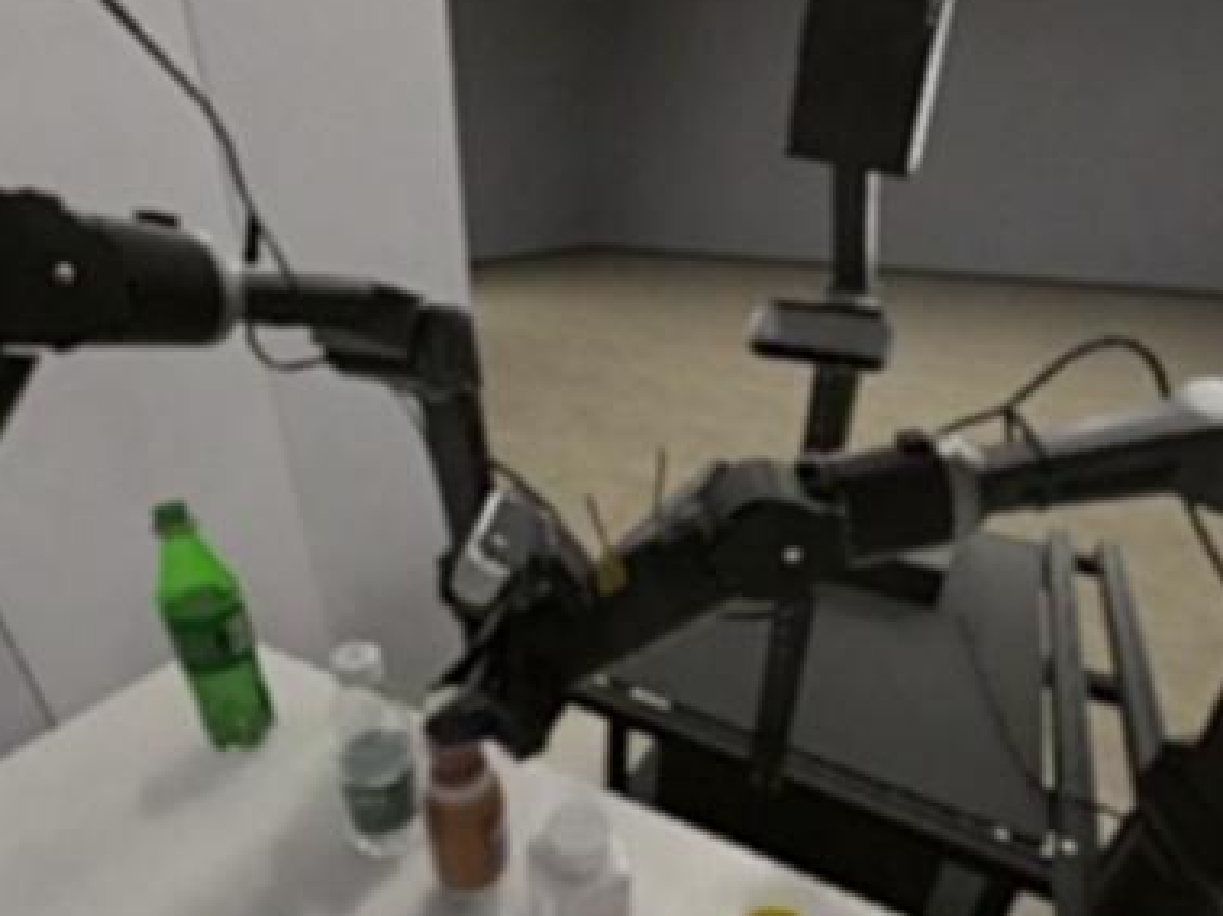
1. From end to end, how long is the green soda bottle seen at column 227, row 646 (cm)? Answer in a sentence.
That's around 23.4 cm.
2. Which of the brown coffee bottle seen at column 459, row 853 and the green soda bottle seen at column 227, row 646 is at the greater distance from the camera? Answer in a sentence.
The green soda bottle is more distant.
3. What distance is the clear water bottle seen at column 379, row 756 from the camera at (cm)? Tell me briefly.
Somewhere near 47.6 cm.
